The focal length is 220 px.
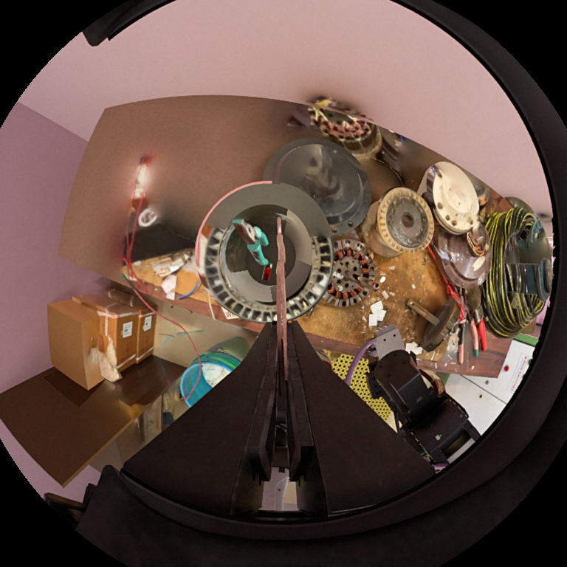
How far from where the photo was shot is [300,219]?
0.844 ft

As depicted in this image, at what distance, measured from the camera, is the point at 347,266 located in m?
0.405

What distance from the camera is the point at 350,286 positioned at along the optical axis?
0.418 meters

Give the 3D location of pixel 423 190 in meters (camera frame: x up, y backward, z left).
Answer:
(0.185, -0.356, -0.279)

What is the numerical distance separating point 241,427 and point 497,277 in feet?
2.165

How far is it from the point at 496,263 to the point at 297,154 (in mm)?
553

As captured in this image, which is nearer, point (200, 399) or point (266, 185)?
point (200, 399)

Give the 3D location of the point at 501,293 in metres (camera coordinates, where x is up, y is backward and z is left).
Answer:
(-0.026, -0.379, -0.565)

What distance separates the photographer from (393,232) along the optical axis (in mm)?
345

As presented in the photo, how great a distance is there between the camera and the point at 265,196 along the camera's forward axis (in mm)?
253

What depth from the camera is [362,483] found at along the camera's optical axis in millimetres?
23

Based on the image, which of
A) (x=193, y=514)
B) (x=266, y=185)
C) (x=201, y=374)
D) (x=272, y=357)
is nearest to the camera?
(x=193, y=514)

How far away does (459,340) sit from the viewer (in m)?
0.444

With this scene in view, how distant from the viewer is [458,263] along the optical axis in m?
0.376

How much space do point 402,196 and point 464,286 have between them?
0.846ft

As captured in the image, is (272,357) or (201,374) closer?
(272,357)

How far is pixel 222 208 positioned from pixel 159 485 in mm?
268
